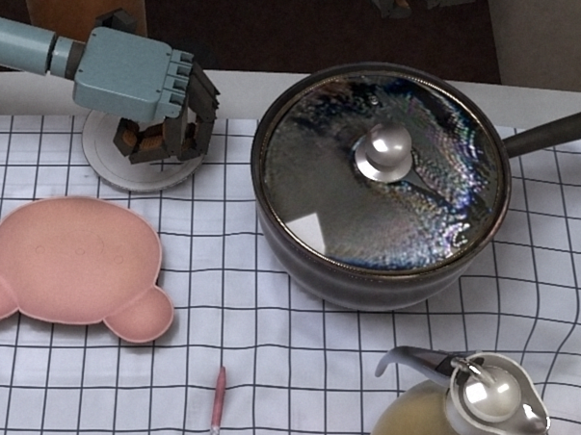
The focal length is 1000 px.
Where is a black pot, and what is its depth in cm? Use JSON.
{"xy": [358, 289], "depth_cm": 100.4}
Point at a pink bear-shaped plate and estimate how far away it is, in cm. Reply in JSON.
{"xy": [119, 252], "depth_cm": 112.3}
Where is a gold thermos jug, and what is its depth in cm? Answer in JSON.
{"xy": [488, 422], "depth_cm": 74.7}
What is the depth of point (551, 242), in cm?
112.6
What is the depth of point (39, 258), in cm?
112.2
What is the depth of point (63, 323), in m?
1.091
